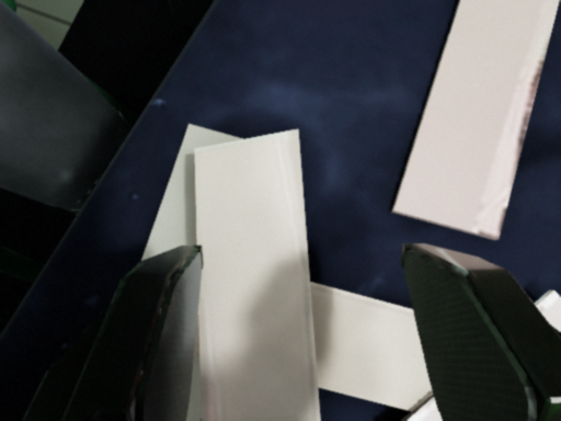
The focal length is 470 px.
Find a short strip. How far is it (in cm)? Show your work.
Position in the image: (443, 181)
Edge pixels: (429, 95), (529, 120)
Apparent size = √((529 − 429)² + (120 − 95)²) = 103 px
Real size ≈ 3.4 cm
Depth = focal length × real size / apparent size = 470 × 3.4 / 103 = 15.5 cm
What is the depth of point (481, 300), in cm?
6.9
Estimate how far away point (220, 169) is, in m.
0.14
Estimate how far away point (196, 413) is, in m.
0.13
